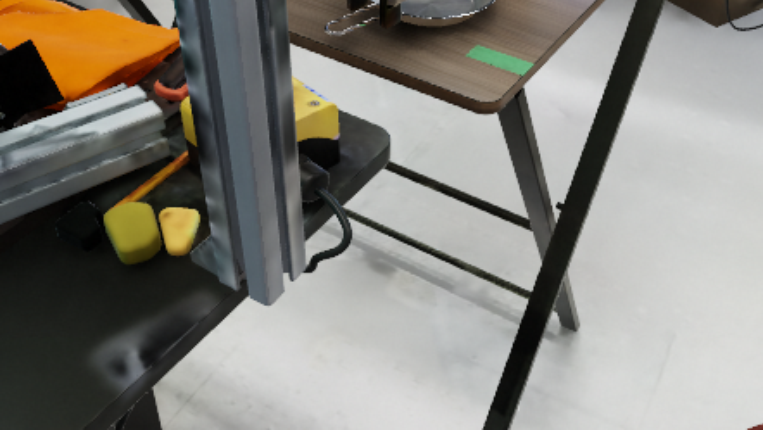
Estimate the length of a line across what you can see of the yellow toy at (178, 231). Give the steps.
Actual size ≈ 2.1 cm
Edges: (162, 231), (196, 231)
Apparent size = 196 − 162 = 34 px
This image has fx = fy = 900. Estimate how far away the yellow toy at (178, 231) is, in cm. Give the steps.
Depth = focal length × actual size ÷ apparent size = 900 × 2.1 ÷ 34 = 55.6 cm
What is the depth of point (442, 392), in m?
1.37
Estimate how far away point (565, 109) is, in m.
2.00
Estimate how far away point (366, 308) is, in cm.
150.2
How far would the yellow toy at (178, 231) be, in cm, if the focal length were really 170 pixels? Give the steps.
Depth = focal length × actual size ÷ apparent size = 170 × 2.1 ÷ 34 = 10.5 cm
